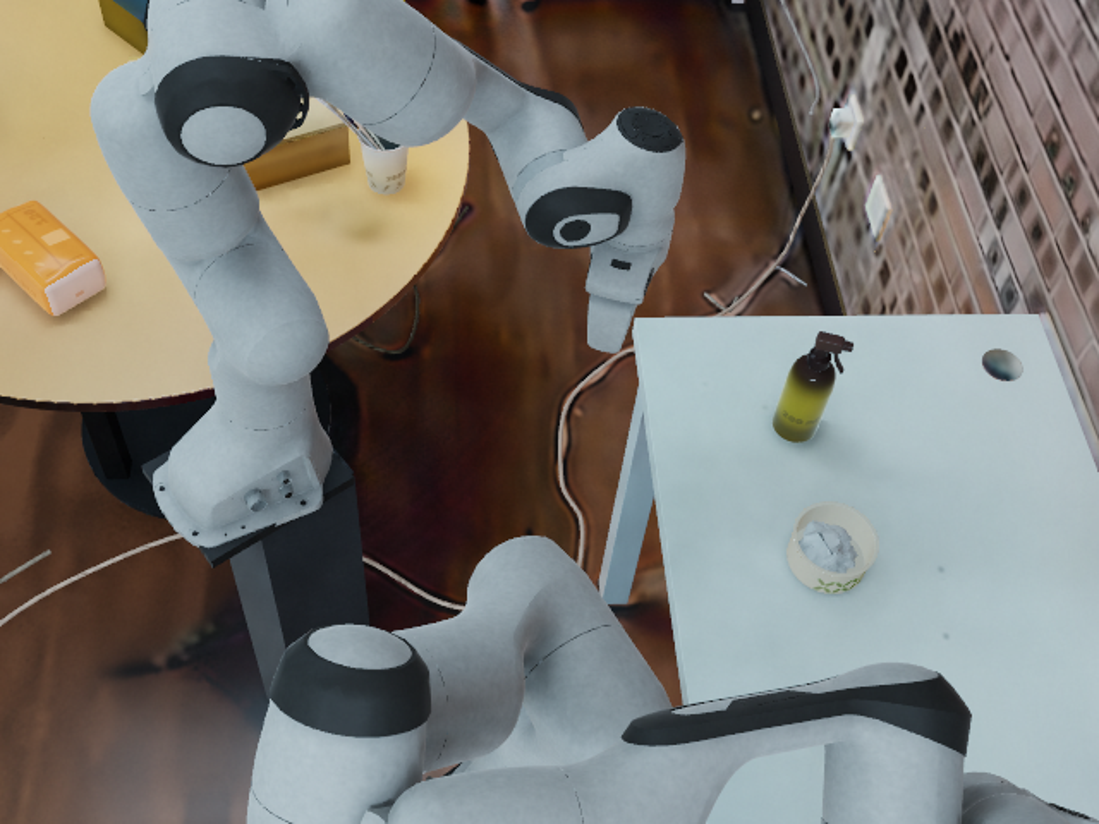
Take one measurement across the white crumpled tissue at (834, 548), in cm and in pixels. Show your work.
Real size ≈ 6.8 cm
Endpoints: (803, 533), (854, 559)
Size in pixels = √((854 - 803)² + (559 - 533)²) = 57 px
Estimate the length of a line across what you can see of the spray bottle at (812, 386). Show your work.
Real size ≈ 6.1 cm
Endpoints: (786, 375), (830, 395)
Size in pixels = √((830 - 786)² + (395 - 375)²) = 48 px
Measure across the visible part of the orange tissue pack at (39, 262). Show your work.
Real size ≈ 10.3 cm
Endpoints: (18, 284), (70, 232)
Size in pixels = √((70 - 18)² + (284 - 232)²) = 74 px
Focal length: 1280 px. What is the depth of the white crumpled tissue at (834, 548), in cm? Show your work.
Distance from the camera = focal length × real size / size in pixels = 1280 × 6.8 / 57 = 152.7 cm
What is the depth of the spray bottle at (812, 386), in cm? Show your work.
Distance from the camera = focal length × real size / size in pixels = 1280 × 6.1 / 48 = 162.7 cm
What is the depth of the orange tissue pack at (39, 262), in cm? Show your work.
Distance from the camera = focal length × real size / size in pixels = 1280 × 10.3 / 74 = 178.2 cm
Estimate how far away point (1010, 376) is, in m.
1.80
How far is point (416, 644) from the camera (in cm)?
96.9
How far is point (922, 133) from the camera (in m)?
2.34
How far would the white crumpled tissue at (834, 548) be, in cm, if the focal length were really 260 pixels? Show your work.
Distance from the camera = focal length × real size / size in pixels = 260 × 6.8 / 57 = 31.0 cm
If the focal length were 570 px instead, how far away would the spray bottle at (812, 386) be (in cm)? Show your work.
Distance from the camera = focal length × real size / size in pixels = 570 × 6.1 / 48 = 72.4 cm
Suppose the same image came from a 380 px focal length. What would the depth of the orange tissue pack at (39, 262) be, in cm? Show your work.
Distance from the camera = focal length × real size / size in pixels = 380 × 10.3 / 74 = 52.9 cm
